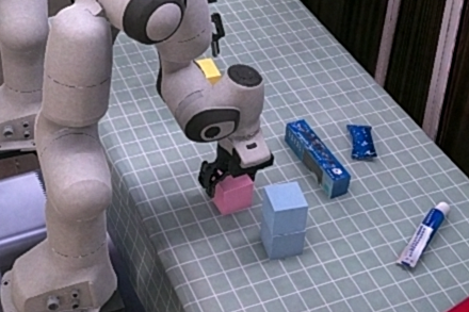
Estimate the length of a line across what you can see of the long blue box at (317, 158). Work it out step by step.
Real size ≈ 21.6 cm
Endpoints: (288, 122), (345, 193)
Size in pixels = √((345 − 288)² + (193 − 122)²) = 91 px
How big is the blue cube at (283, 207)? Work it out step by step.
Real size ≈ 9.7 cm
Endpoints: (280, 184), (288, 232)
Size in pixels = √((288 − 280)² + (232 − 184)²) = 49 px
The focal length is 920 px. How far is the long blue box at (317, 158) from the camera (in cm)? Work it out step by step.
Distance = focal length × real size / size in pixels = 920 × 21.6 / 91 = 218.4 cm
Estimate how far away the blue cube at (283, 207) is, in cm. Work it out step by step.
Distance = focal length × real size / size in pixels = 920 × 9.7 / 49 = 182.1 cm
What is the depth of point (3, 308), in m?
1.733
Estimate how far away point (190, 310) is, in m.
1.767
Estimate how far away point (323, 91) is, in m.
2.331
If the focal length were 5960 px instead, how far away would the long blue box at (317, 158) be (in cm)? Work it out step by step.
Distance = focal length × real size / size in pixels = 5960 × 21.6 / 91 = 1414.7 cm
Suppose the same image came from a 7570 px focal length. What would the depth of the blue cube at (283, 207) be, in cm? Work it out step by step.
Distance = focal length × real size / size in pixels = 7570 × 9.7 / 49 = 1498.6 cm
